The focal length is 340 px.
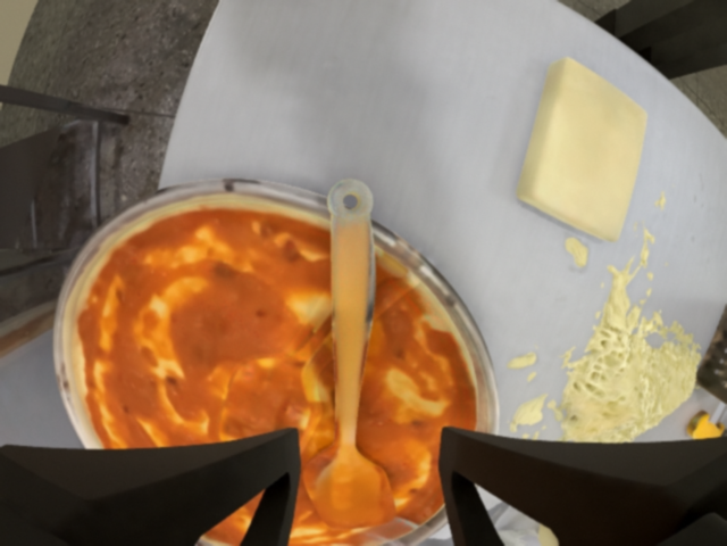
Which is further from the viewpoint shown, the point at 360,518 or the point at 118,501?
the point at 360,518

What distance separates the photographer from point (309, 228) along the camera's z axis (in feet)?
0.583

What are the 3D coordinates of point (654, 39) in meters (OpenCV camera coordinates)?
(0.457, -0.366, 0.301)

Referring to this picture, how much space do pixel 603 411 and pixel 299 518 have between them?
269 mm

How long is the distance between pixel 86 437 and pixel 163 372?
12.7cm

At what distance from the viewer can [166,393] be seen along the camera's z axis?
21.0cm

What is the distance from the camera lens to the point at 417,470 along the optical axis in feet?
0.743

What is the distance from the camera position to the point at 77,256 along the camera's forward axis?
6.57 inches

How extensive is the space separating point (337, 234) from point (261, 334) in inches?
3.27

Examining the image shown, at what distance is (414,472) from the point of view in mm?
227

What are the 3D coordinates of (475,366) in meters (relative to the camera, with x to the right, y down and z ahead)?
(0.069, 0.058, 0.198)

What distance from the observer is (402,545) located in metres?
0.228

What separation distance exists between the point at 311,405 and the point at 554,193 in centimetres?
20.0

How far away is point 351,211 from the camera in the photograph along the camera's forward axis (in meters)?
0.163

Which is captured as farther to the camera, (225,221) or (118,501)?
(225,221)

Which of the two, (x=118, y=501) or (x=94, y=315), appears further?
(x=94, y=315)

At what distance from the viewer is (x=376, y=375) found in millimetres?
207
